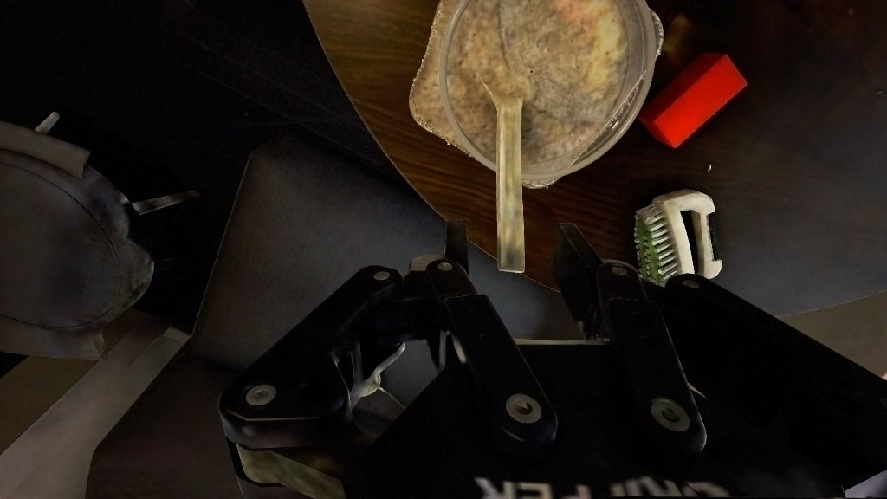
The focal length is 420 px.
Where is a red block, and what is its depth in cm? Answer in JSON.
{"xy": [689, 89], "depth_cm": 28.8}
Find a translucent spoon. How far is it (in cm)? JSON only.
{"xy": [507, 192], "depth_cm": 17.8}
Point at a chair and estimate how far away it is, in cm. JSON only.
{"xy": [88, 229], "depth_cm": 99.3}
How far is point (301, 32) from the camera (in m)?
1.246
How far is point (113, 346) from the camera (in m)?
1.513
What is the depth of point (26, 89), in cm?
130.7
